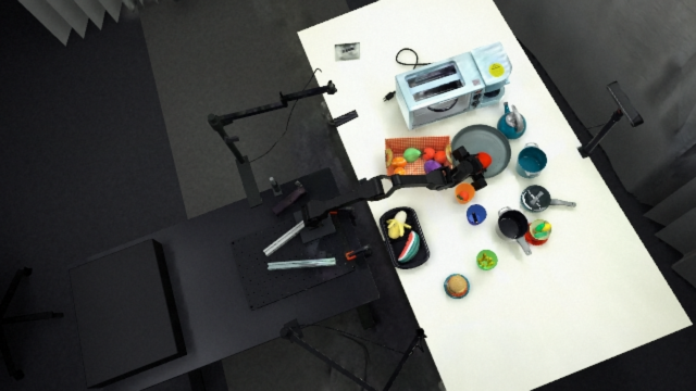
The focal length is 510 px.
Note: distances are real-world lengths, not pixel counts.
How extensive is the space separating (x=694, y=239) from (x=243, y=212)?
85.23 inches

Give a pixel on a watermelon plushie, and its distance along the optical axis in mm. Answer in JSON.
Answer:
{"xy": [408, 250], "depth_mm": 1993}

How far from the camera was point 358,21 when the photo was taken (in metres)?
2.449

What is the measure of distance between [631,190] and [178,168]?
8.632ft

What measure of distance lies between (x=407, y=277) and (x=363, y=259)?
0.187 metres

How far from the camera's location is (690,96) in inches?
81.32

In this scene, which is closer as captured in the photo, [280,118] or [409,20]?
[409,20]

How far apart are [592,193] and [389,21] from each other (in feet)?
3.948

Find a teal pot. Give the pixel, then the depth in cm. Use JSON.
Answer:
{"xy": [535, 162], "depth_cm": 210.6}

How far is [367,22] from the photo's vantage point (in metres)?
2.441

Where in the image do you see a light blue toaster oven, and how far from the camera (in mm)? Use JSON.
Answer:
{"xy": [475, 74], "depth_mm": 2049}

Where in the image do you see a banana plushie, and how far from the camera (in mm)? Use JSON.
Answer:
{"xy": [394, 227], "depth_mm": 2027}

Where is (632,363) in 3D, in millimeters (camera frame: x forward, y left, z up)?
(2517, -1411, -834)

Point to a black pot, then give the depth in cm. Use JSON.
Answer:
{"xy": [507, 228], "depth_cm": 202.2}

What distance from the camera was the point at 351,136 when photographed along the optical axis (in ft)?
7.367

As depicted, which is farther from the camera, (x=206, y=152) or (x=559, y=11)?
(x=206, y=152)

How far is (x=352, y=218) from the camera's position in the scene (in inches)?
85.56

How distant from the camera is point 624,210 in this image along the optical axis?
277.5cm

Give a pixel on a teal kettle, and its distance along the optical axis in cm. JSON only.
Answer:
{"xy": [514, 131], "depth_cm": 210.4}

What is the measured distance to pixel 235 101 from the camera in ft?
10.811

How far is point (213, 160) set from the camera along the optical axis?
3169 mm

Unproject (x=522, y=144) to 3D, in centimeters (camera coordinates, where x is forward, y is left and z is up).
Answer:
(214.0, -73.6, 21.3)

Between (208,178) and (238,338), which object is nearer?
(238,338)
